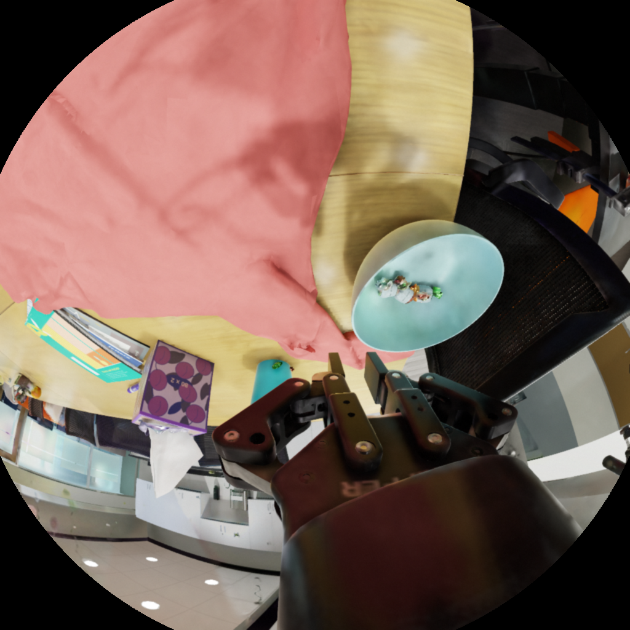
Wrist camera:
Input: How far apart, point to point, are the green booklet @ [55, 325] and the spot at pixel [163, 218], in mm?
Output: distance from the green booklet @ [55, 325] to the spot at pixel [163, 218] is roughly 363 mm
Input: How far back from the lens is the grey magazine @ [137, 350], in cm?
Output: The camera sees the grey magazine @ [137, 350] at a depth of 34.7 cm.
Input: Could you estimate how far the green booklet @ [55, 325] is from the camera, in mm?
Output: In camera coordinates, the green booklet @ [55, 325] has a depth of 246 mm.
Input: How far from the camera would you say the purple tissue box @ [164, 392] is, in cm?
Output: The purple tissue box @ [164, 392] lies at roughly 29.7 cm from the camera.
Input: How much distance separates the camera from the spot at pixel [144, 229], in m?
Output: The z-distance from the camera to the spot at pixel [144, 229] is 0.171 m.
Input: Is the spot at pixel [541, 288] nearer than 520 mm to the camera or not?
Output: Yes.
